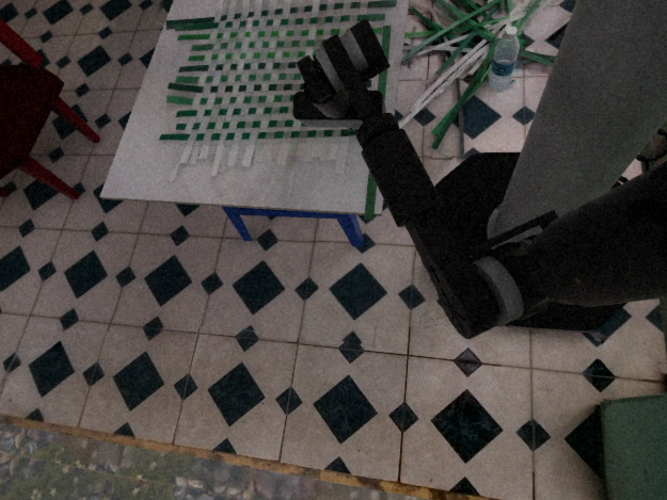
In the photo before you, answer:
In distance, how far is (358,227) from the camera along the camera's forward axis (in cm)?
123.1

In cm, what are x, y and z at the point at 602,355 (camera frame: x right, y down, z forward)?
(65.9, 25.9, 107.6)

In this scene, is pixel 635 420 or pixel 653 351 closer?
pixel 635 420

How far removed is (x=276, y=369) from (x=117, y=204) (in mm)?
832

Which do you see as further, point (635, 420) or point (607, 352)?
point (607, 352)

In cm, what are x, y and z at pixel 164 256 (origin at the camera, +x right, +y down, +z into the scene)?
(-54.4, 2.1, 140.9)

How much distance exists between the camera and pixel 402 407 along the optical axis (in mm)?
1115

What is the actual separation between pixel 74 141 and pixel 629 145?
1778 mm

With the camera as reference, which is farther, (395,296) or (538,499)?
(395,296)

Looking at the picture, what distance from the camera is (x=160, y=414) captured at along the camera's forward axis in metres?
1.223

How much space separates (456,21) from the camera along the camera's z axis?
58.96 inches

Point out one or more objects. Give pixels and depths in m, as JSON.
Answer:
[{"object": "clear plastic water bottle", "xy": [499, 66], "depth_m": 1.312}, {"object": "red chair", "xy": [19, 93], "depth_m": 1.367}, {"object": "cut green strip", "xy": [448, 123], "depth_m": 1.375}]

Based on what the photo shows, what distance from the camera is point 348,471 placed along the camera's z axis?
1.084 m

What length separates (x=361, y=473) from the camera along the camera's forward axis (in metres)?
1.077

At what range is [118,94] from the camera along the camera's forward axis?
1.721m

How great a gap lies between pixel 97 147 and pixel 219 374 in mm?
1011

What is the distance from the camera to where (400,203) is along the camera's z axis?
50.3cm

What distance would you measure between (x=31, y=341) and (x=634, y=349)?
1.720 m
